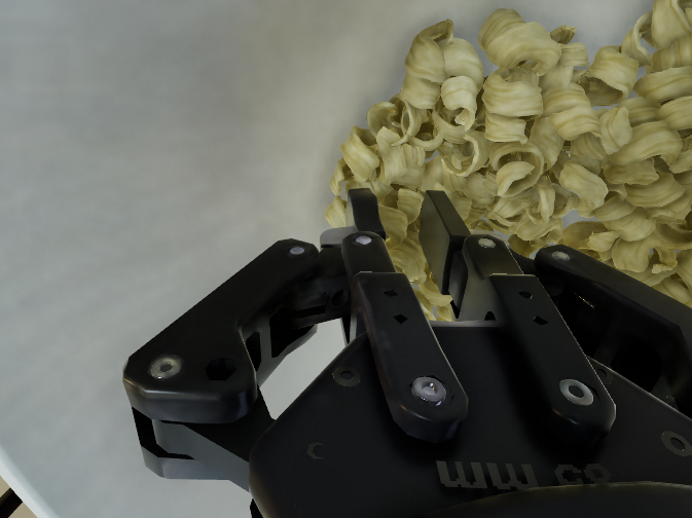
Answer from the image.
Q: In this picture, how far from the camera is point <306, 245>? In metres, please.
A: roughly 0.121 m
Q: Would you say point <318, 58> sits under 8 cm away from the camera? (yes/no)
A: no
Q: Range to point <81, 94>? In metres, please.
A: roughly 0.086 m
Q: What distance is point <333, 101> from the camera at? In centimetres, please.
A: roughly 16.3 cm
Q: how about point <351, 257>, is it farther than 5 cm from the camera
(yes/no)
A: yes
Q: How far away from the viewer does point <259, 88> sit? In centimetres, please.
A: roughly 13.0 cm
